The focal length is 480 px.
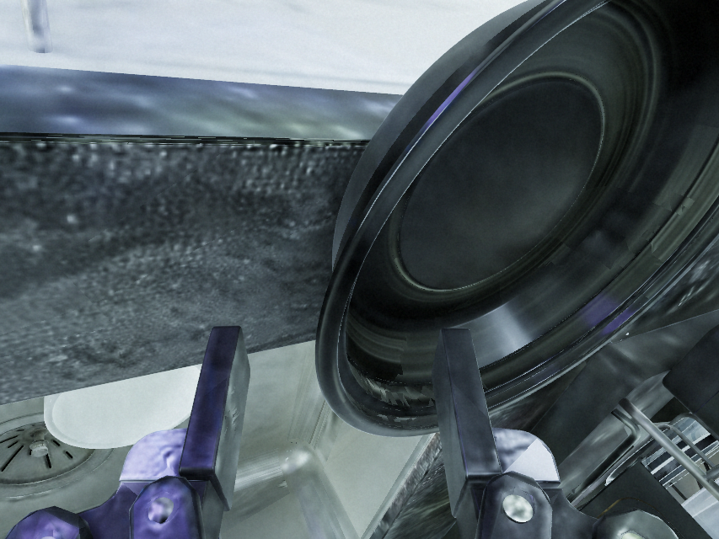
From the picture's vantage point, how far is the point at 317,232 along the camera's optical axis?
15.2 centimetres

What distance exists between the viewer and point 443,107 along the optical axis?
3.58 inches

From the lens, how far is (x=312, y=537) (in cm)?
50.5

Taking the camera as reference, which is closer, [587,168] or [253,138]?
[253,138]

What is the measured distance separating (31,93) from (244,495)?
1.642 feet

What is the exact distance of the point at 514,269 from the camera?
0.740 feet

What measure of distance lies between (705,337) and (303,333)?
244 millimetres

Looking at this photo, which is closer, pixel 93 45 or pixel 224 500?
pixel 224 500

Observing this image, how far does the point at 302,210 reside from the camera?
5.65 inches

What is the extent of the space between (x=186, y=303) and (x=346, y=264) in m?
0.07

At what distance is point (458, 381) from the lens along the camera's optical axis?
0.11 metres

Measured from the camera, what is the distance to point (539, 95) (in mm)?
156

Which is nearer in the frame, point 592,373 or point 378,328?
point 378,328

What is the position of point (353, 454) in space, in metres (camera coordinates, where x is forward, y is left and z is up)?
(0.467, 0.006, -0.180)

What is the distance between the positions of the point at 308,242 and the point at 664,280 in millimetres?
165

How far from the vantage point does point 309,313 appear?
0.18 metres

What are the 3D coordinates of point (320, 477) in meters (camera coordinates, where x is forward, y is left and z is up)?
(0.535, 0.044, -0.233)
